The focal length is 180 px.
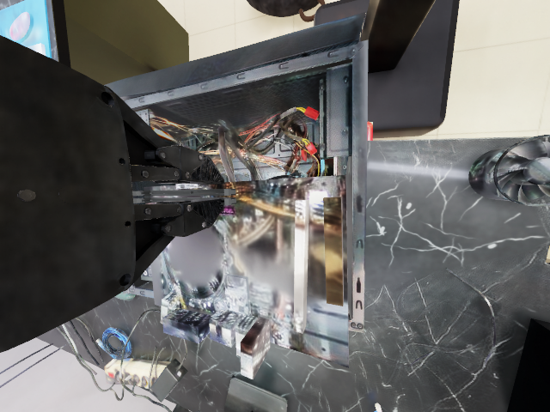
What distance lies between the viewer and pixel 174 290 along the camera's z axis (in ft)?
0.808

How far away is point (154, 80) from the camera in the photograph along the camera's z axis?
269 mm

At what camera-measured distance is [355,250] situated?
21.5 centimetres

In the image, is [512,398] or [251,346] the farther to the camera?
[512,398]

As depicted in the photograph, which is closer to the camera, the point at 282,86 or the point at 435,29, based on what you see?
the point at 282,86

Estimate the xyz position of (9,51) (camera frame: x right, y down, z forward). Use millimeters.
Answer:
(-63, -37, 42)

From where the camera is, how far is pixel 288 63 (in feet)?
0.688

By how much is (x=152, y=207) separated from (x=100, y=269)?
4.3cm

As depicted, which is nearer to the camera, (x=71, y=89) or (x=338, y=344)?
(x=71, y=89)

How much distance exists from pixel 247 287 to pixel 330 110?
0.763 feet

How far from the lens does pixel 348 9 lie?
0.804 m

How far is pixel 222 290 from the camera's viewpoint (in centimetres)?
21.3

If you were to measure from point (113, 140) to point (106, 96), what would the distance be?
1.6 cm

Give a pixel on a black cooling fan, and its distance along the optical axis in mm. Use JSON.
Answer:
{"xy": [496, 181], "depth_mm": 265}

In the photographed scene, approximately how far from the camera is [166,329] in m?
0.212

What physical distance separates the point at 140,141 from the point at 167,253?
188 millimetres

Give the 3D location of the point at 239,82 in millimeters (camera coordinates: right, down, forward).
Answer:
(-45, -157, 228)

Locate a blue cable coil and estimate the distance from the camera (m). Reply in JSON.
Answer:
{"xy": [106, 348], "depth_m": 0.643}

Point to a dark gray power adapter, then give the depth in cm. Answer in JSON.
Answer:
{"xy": [165, 378], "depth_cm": 51.7}

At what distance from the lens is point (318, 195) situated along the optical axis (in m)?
0.159
